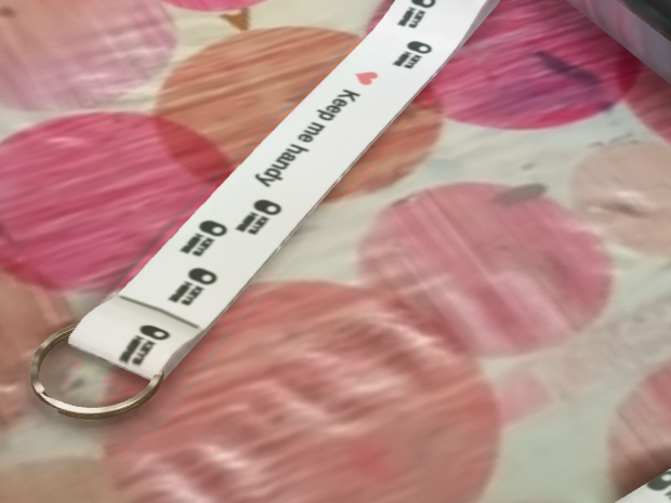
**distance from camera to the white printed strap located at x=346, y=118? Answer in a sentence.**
The depth of the white printed strap located at x=346, y=118 is 0.386 m.

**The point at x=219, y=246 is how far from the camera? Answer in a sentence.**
From the look of it, the point at x=219, y=246 is 0.355 m from the camera.

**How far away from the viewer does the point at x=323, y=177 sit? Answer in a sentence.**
Along the camera's viewing axis, the point at x=323, y=177 is 0.370 m out.

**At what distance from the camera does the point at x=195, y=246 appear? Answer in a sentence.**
Seen from the camera, the point at x=195, y=246 lies at a depth of 0.355 m.

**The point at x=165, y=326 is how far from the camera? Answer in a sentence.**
The camera's distance to the point at x=165, y=326 comes out to 0.336 m.

